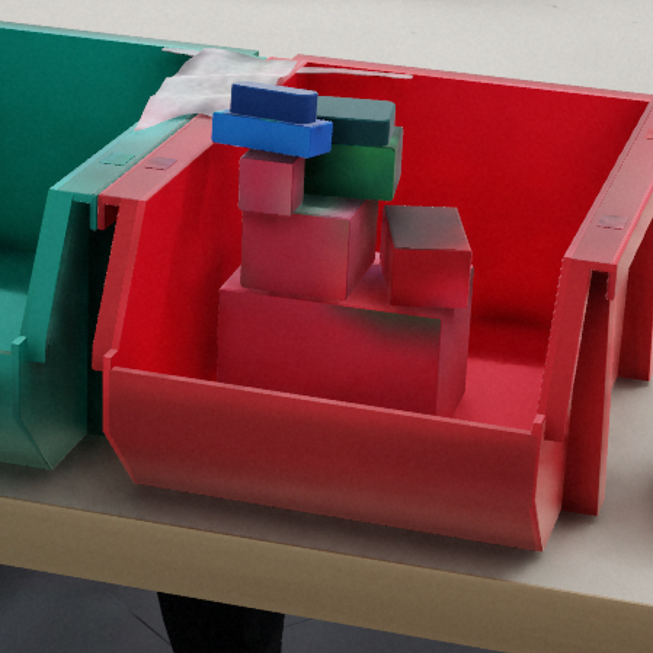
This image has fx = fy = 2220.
Calculate the distance from the spot at pixel (x=60, y=391) to the red toy brick at (x=437, y=268).
Answer: roughly 98mm
Do you think the spot at pixel (x=535, y=122) or the blue toy brick at (x=277, y=118) is closer to the camera?
Answer: That's the blue toy brick at (x=277, y=118).
Let me know the depth of the spot at pixel (x=342, y=19).
Answer: Roughly 994mm from the viewpoint.
Is the gap between the camera and the red toy brick at (x=437, y=268) smaller than 310mm? Reply YES or NO.
Answer: NO
What's the distance from my viewpoint to the spot at pixel (x=370, y=613)?
Answer: Looks like 521mm.
camera-to-spot at pixel (x=162, y=16) minus camera-to-spot at pixel (x=60, y=391)?
Answer: 436mm farther.
Is the spot at pixel (x=610, y=12) further back in the scene than the spot at pixel (x=287, y=645)? Reply YES or NO.
Answer: NO
